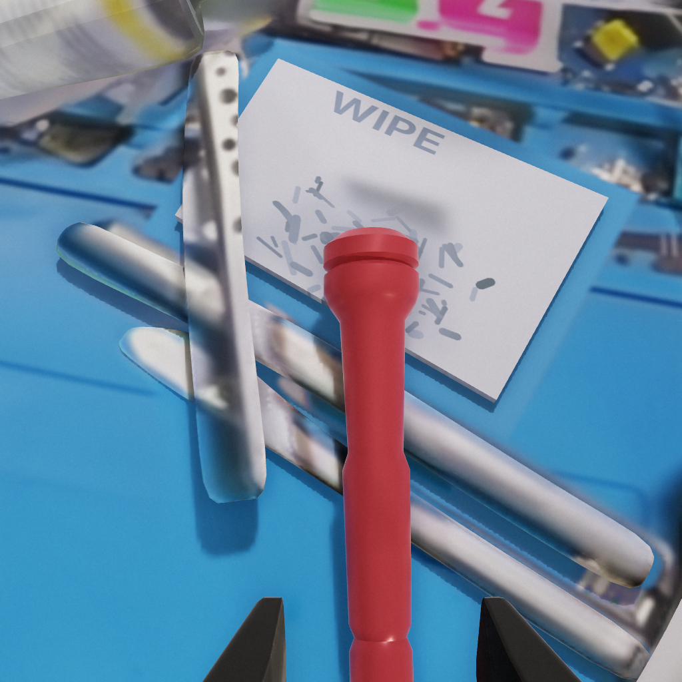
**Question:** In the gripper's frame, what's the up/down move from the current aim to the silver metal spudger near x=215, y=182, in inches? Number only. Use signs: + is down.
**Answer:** -1.8

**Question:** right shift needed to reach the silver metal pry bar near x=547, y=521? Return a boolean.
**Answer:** True

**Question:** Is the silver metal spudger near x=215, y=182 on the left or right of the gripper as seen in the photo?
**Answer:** left

